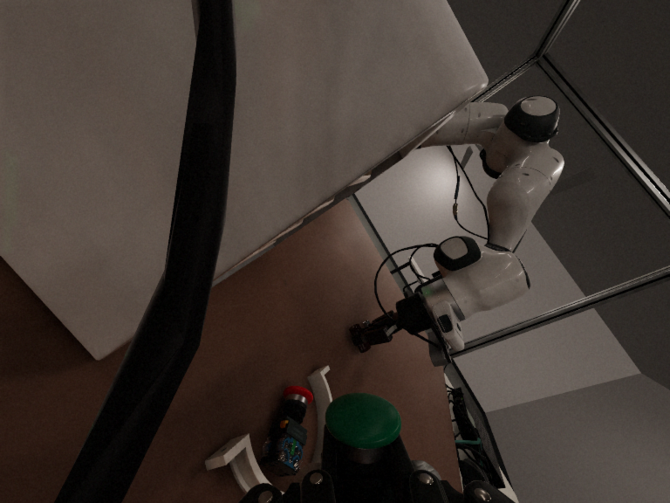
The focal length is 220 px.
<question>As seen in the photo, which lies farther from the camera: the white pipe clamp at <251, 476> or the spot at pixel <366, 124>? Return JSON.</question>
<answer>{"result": "white pipe clamp at <251, 476>"}</answer>
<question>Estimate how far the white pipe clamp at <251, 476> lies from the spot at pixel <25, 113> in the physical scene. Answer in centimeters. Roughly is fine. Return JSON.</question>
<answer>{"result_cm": 30}</answer>
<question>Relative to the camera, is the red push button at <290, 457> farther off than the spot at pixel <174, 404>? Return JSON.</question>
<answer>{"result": true}</answer>
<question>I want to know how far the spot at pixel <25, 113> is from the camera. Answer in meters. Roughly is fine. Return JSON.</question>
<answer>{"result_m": 0.11}</answer>
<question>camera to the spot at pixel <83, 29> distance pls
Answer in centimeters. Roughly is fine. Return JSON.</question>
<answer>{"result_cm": 9}</answer>
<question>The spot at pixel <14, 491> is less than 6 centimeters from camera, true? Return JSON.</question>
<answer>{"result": false}</answer>
